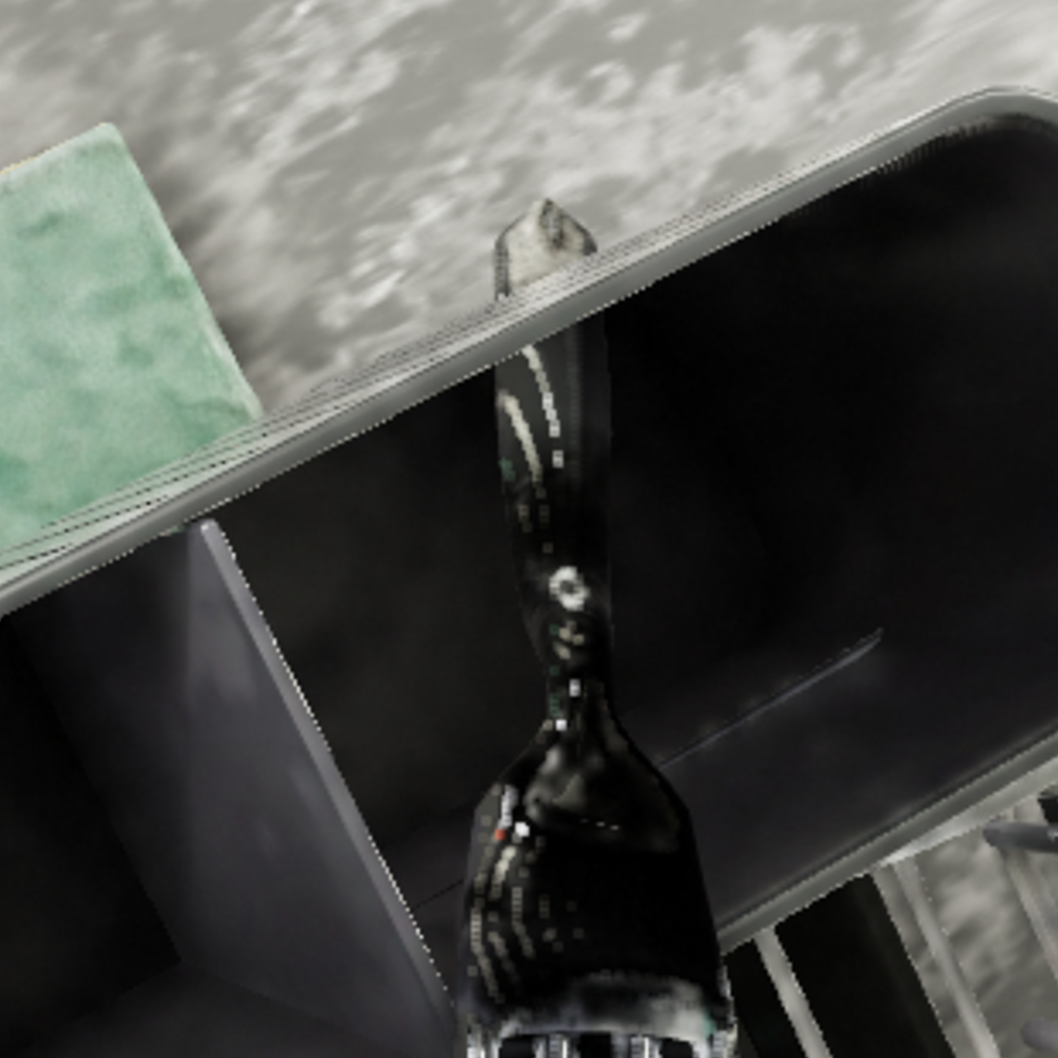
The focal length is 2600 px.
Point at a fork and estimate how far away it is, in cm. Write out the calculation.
Pixel: (558, 844)
Endpoints: (467, 875), (703, 875)
Size in the image = 703 - 467 = 236 px
Actual size ≈ 2.2 cm
Depth = focal length · actual size / size in the image = 2600 · 2.2 / 236 = 24.2 cm
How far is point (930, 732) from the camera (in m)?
0.27
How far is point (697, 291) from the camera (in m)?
0.33
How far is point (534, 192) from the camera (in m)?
0.41
